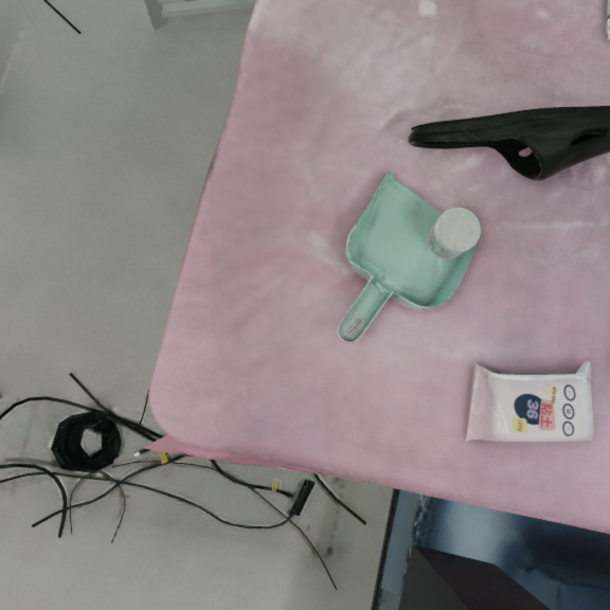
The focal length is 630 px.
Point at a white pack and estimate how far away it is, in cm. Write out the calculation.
Position in the image: (568, 405)
Endpoints: (470, 404), (591, 401)
Size in the image = √((591 - 470)² + (404 - 401)²) = 121 px
Real size ≈ 13.2 cm
Distance = focal length · real size / size in the image = 630 · 13.2 / 121 = 68.7 cm
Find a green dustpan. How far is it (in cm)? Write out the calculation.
Position in the image: (396, 243)
Endpoints: (346, 243), (443, 303)
Size in the image = √((443 - 346)² + (303 - 243)²) = 114 px
Real size ≈ 12.7 cm
Distance = focal length · real size / size in the image = 630 · 12.7 / 114 = 70.2 cm
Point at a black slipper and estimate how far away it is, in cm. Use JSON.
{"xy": [574, 137], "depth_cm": 67.5}
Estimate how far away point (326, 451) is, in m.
0.695
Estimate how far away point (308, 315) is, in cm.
71.3
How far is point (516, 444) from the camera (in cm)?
72.6
